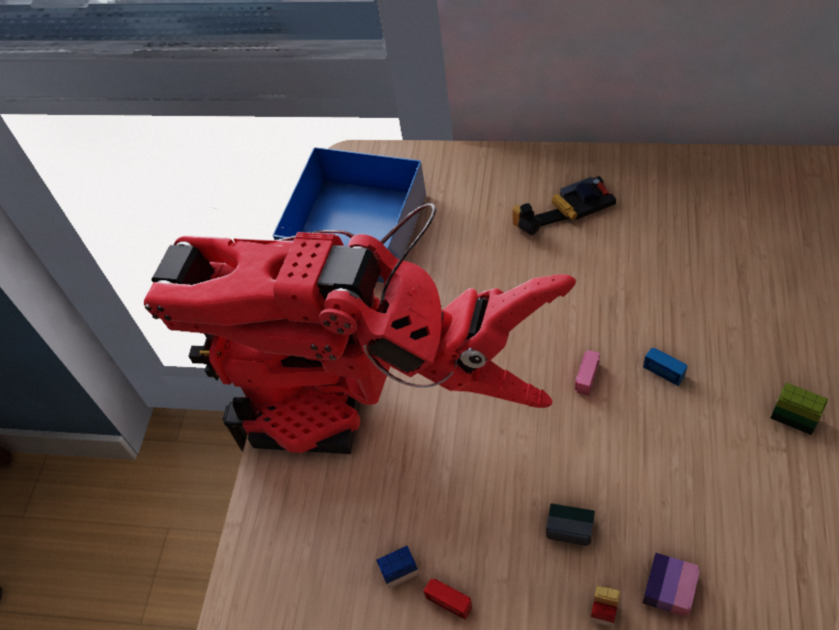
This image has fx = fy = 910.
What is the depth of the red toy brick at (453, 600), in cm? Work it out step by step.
Real size: about 3.5 cm
Edge pixels: (425, 585), (471, 610)
Apparent size = sqrt((471 - 425)^2 + (610 - 585)^2) = 52 px
Depth = focal length * real size / apparent size = 910 * 3.5 / 52 = 61.2 cm
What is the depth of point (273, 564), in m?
0.651
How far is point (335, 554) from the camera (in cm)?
65.1
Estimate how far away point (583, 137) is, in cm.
84.6
